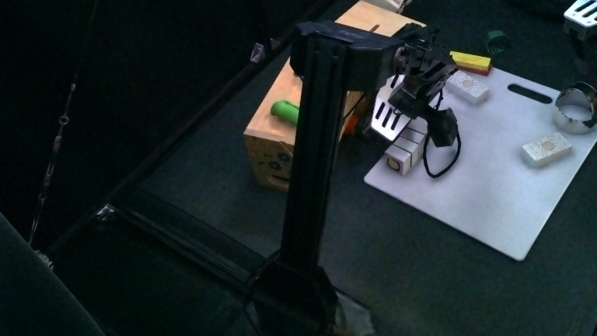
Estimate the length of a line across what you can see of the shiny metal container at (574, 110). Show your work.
Physical size ≈ 8.6 cm
Endpoints: (574, 82), (574, 134)
Apparent size = 134 - 82 = 52 px
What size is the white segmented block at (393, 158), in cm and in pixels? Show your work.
Physical size ≈ 4.8 cm
Endpoints: (384, 154), (410, 166)
Apparent size = sqrt((410 - 384)^2 + (166 - 154)^2) = 29 px
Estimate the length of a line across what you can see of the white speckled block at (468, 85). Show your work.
Physical size ≈ 4.3 cm
Endpoints: (461, 98), (473, 77)
Apparent size = sqrt((473 - 461)^2 + (98 - 77)^2) = 24 px
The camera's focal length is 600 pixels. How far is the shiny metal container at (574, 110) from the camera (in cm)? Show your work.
Depth = focal length * physical size / apparent size = 600 * 8.6 / 52 = 99.2 cm
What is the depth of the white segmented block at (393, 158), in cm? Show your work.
Depth = focal length * physical size / apparent size = 600 * 4.8 / 29 = 99.3 cm
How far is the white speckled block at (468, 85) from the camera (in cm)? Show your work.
Depth = focal length * physical size / apparent size = 600 * 4.3 / 24 = 107.5 cm
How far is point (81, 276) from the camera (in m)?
0.928
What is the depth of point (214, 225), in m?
0.961
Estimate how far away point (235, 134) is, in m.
1.092
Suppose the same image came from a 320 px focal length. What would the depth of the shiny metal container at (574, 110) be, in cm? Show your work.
Depth = focal length * physical size / apparent size = 320 * 8.6 / 52 = 52.9 cm
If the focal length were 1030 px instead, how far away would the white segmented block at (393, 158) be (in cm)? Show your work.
Depth = focal length * physical size / apparent size = 1030 * 4.8 / 29 = 170.5 cm
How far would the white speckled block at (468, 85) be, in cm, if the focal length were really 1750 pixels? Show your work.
Depth = focal length * physical size / apparent size = 1750 * 4.3 / 24 = 313.5 cm
